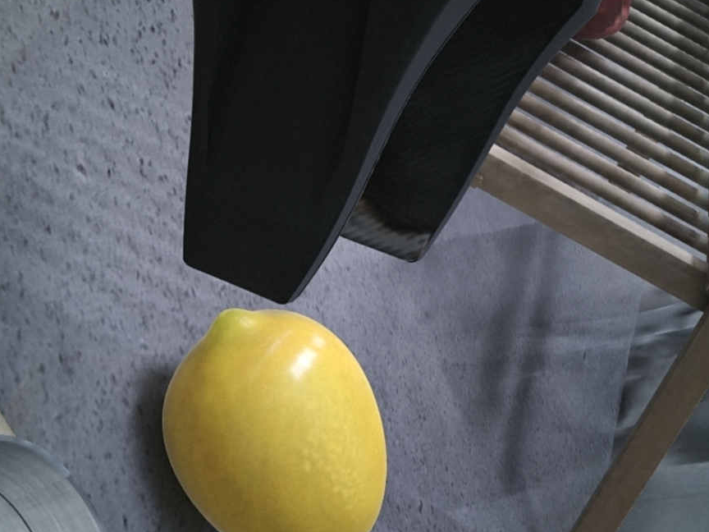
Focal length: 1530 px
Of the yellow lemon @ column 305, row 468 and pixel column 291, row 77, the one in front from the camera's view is pixel column 291, row 77.
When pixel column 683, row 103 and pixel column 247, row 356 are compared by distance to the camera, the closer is pixel column 247, row 356.
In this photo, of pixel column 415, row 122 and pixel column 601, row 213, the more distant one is pixel column 601, row 213.
